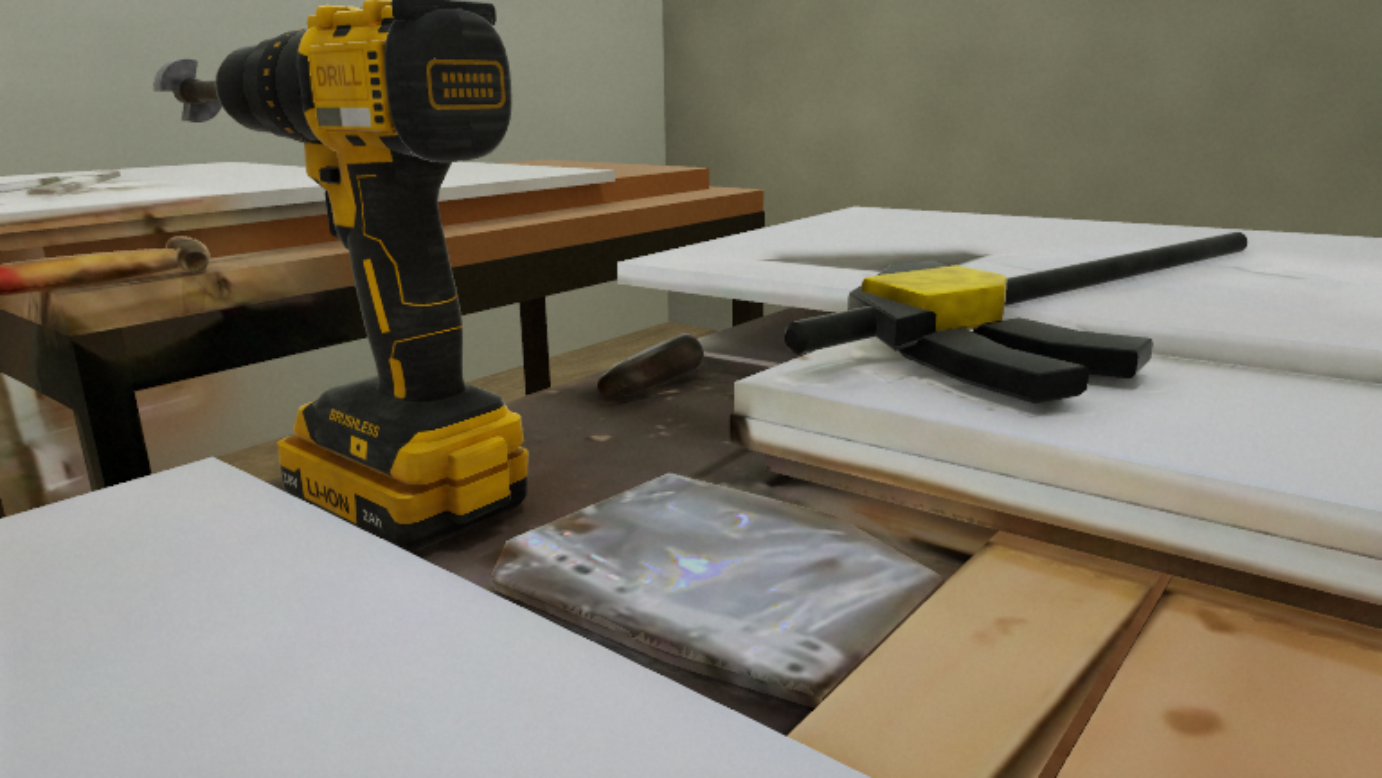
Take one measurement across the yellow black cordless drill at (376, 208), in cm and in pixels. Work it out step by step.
Actual span ≈ 22.4 cm
Edge pixels: (313, 14), (479, 523)
Span in pixels = sqrt((479 - 313)^2 + (523 - 14)^2) = 535 px
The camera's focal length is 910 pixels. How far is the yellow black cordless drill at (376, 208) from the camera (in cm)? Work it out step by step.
Distance from the camera = focal length * actual span / span in pixels = 910 * 22.4 / 535 = 38.1 cm
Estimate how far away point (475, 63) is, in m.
0.352
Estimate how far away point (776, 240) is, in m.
0.759
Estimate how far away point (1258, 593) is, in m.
0.338
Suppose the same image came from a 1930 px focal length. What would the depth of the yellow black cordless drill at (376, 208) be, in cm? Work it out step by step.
Distance from the camera = focal length * actual span / span in pixels = 1930 * 22.4 / 535 = 80.8 cm
